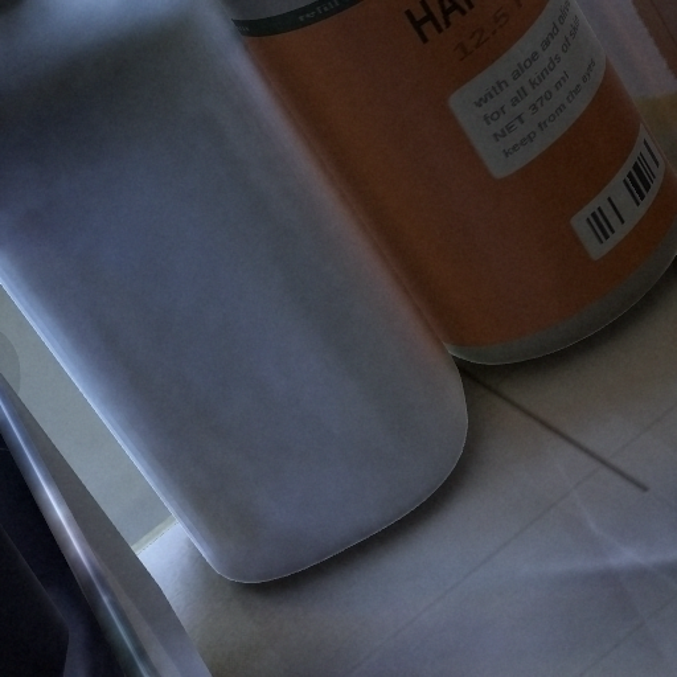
the spot at (x=120, y=251) depth (from camera) (meters):
0.526
the spot at (x=105, y=225) distance from viewpoint (meters):
0.523
lens-to-spot at (x=558, y=508) distance (meters):
0.538
camera-to-spot at (x=269, y=414) distance (meters):
0.546
